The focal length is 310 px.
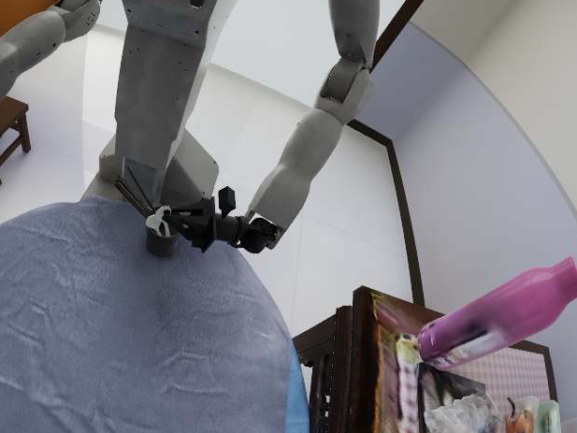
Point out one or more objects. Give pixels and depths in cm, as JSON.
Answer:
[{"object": "pink thermos", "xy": [465, 333], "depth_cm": 49.9}]

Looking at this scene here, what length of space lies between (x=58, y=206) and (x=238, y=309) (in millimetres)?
513

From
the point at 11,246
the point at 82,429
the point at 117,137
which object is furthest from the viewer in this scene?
the point at 117,137

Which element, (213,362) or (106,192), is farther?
(106,192)

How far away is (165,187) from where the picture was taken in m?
1.101

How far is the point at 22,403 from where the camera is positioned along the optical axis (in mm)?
349

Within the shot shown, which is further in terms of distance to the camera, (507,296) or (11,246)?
(11,246)

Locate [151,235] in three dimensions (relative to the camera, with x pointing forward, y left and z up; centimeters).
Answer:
(61.3, 29.3, -4.0)

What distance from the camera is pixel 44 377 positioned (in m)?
0.403

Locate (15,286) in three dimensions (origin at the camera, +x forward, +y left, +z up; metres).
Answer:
(0.462, 0.577, -0.149)

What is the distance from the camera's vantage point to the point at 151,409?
18.73 inches

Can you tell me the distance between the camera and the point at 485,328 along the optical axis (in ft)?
1.517

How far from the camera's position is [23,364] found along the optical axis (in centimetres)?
39.3

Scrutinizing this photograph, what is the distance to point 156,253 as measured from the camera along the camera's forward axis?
2.166 ft

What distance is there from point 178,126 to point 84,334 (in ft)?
1.698

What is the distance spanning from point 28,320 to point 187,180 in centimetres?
75.2

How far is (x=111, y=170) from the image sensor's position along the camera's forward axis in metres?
1.047

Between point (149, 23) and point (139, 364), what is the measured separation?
67.3 centimetres
